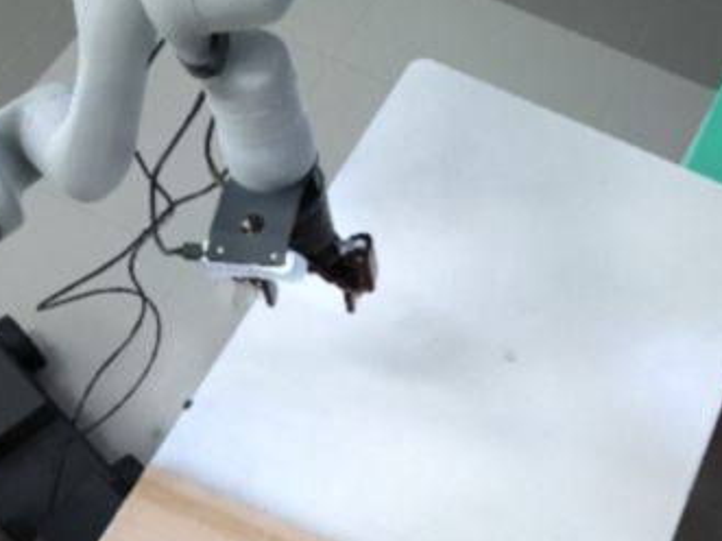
Which object, the surface at (483, 160) or the surface at (199, 147), has more distance to the camera?
The surface at (199, 147).
Say the depth of the surface at (251, 363). Answer in metres.
About 1.15 m.
the camera and the surface at (73, 142) more than 0.6 m apart? (Y/N)
Y.
What is the depth value of the surface at (620, 256)? Answer in metres.
About 1.24 m.
